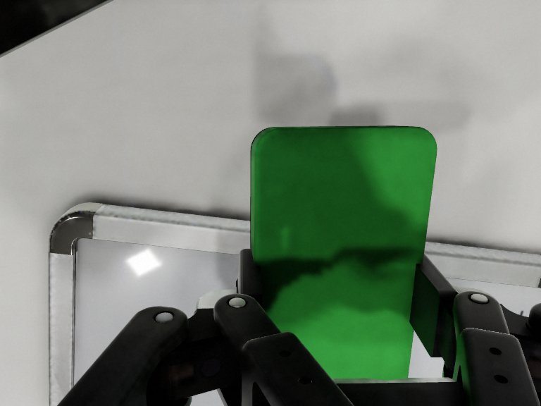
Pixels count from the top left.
Checking: how far is pixel 282,405 from my camera right now?
Roughly 8.3 cm.
what is distance of pixel 176,222 to the camera
Around 22.3 cm.
Work out how far pixel 224,261 is from the camera's viewpoint.
About 23.3 cm from the camera.
So how far away from us is pixel 294,63 in this picture?
It's roughly 21.4 cm from the lens.
For this image, determine the depth of pixel 268,22.
Roughly 20.8 cm.
